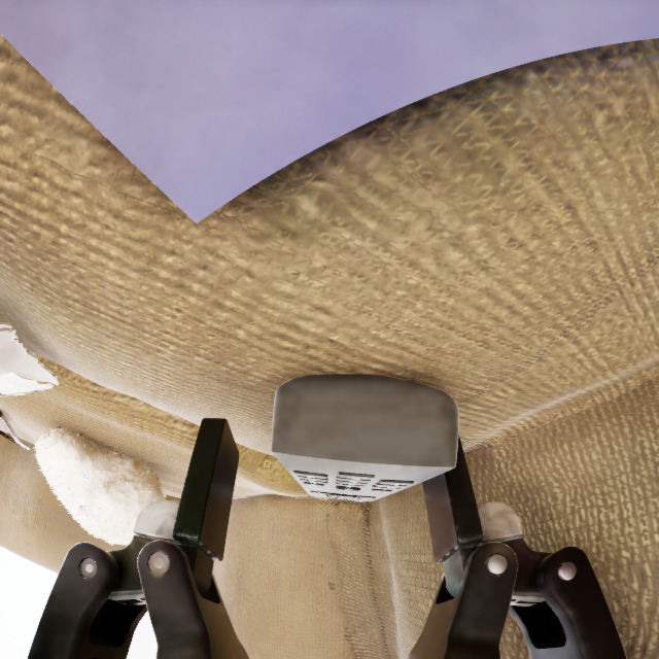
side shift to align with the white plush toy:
Left 158 mm
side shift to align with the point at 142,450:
Left 145 mm
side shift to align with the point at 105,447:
Left 187 mm
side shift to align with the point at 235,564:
Left 104 mm
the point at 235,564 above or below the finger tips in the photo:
Below
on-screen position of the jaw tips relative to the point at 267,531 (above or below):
Above
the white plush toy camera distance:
183 mm
